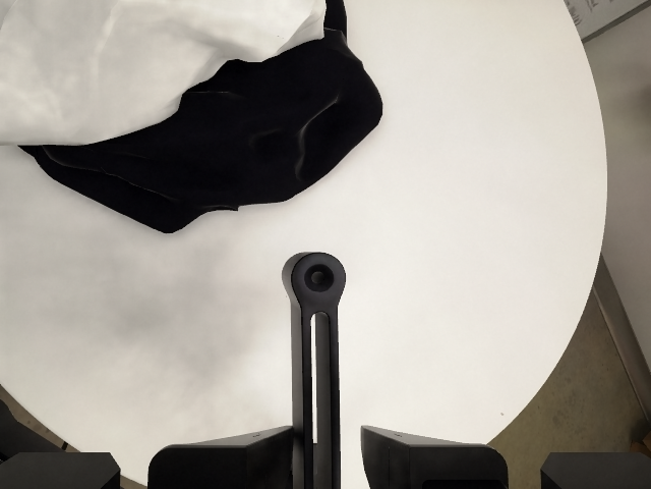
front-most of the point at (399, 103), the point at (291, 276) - the point at (291, 276)
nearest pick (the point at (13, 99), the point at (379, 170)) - the point at (13, 99)
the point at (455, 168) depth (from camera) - 47 cm
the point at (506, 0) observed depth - 51 cm
